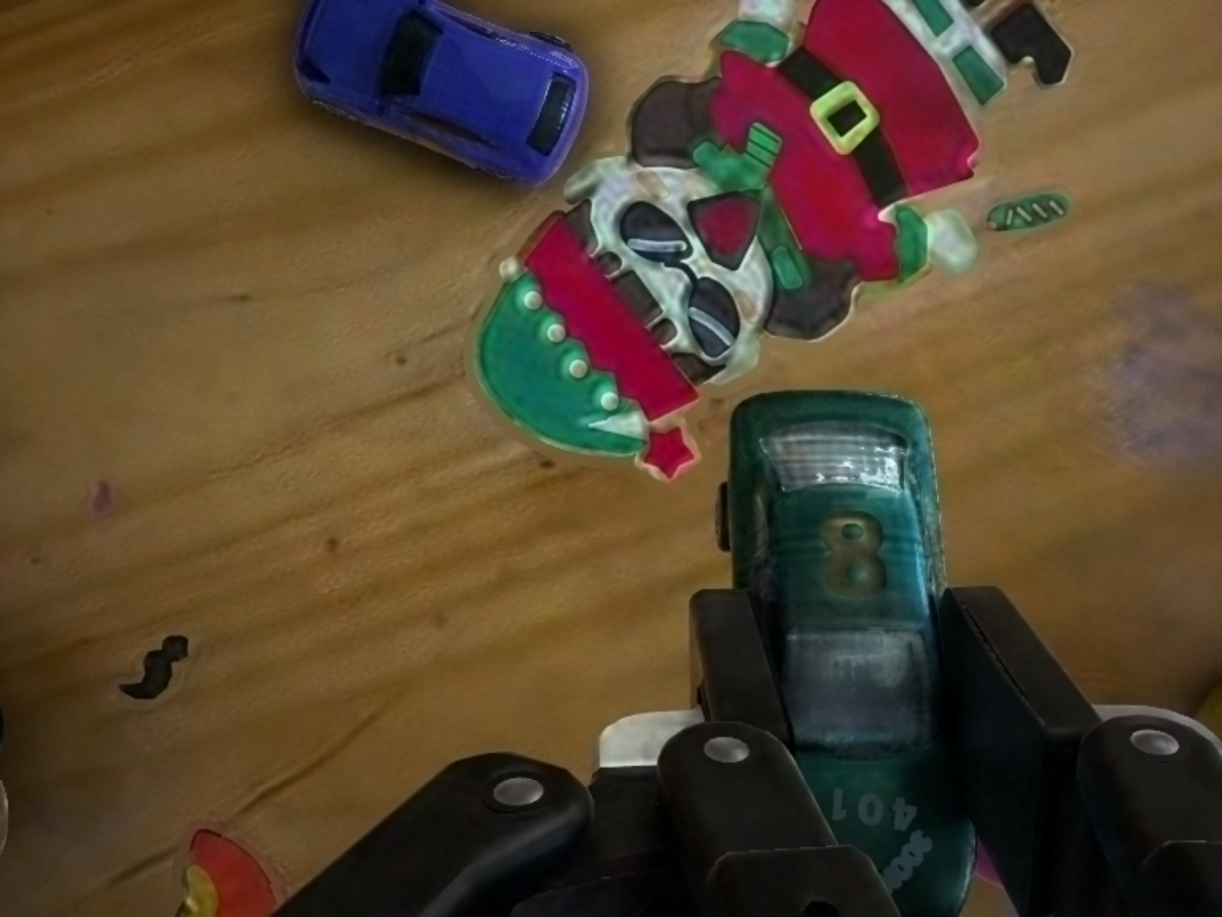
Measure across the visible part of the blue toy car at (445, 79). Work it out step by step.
Physical size ≈ 6.8 cm
Edges: (297, 30), (580, 124)
Size in the image = sqrt((580 - 297)^2 + (124 - 30)^2) = 298 px
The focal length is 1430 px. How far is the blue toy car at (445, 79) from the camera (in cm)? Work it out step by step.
Distance = focal length * physical size / size in the image = 1430 * 6.8 / 298 = 32.6 cm
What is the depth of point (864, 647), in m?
0.161
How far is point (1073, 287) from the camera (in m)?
0.359
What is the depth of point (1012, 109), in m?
0.355
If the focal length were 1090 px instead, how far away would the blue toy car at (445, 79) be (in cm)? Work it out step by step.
Distance = focal length * physical size / size in the image = 1090 * 6.8 / 298 = 24.9 cm
